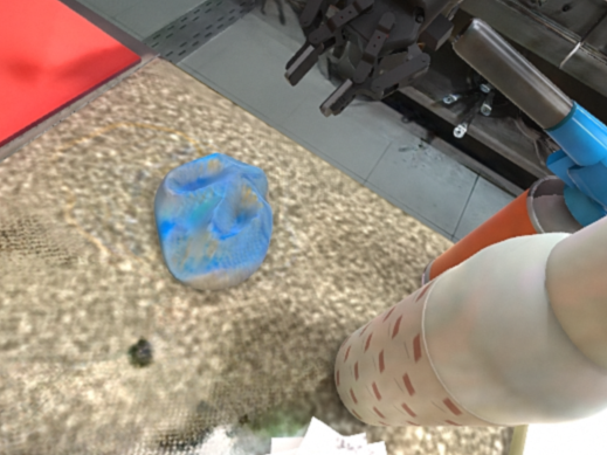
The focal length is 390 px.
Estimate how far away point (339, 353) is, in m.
0.320
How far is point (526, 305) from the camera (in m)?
0.136
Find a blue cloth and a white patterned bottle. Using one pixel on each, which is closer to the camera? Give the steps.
Blue cloth: at (199, 241), depth ≈ 32.0 cm
White patterned bottle: at (514, 354), depth ≈ 13.8 cm
Compare the depths: 13.8 < 32.0
Closer to the camera: white patterned bottle
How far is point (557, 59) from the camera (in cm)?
123.2
